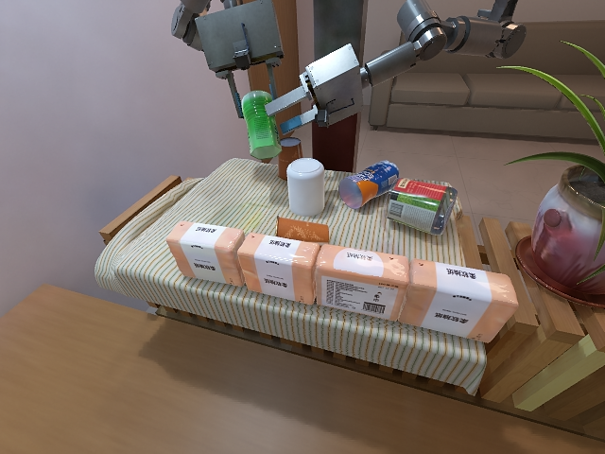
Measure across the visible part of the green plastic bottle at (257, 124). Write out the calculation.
Actual span ≈ 5.9 cm
Edges: (246, 127), (275, 121)
Span in the image = √((275 − 246)² + (127 − 121)²) = 30 px
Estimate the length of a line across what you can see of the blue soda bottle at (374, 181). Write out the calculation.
Actual span ≈ 13.4 cm
Edges: (341, 198), (398, 169)
Span in the image = √((398 − 341)² + (198 − 169)²) = 64 px
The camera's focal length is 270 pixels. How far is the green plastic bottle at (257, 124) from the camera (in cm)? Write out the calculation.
Distance = focal length × actual span / span in the image = 270 × 5.9 / 30 = 53.1 cm
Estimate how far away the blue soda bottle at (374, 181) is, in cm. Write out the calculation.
Distance = focal length × actual span / span in the image = 270 × 13.4 / 64 = 56.5 cm
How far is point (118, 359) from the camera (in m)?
0.656
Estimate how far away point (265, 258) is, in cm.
35.7
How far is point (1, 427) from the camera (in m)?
0.559
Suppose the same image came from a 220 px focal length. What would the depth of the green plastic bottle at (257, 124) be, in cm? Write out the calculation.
Distance = focal length × actual span / span in the image = 220 × 5.9 / 30 = 43.3 cm
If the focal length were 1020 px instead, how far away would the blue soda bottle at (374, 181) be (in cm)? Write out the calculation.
Distance = focal length × actual span / span in the image = 1020 × 13.4 / 64 = 213.6 cm
